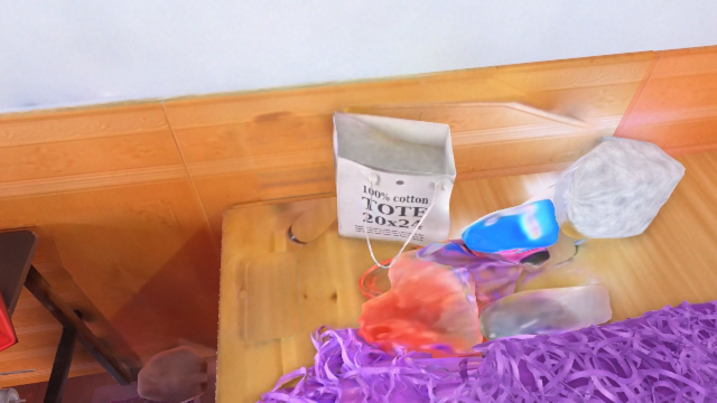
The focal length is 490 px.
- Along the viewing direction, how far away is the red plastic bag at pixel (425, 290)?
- 82.9 centimetres
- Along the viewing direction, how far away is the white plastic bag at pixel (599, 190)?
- 93.8 centimetres
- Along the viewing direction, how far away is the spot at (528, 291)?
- 87.1 centimetres
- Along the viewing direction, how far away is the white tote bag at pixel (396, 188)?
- 80.1 centimetres
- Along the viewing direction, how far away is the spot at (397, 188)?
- 80.1 centimetres
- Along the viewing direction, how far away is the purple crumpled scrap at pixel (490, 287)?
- 87.3 centimetres
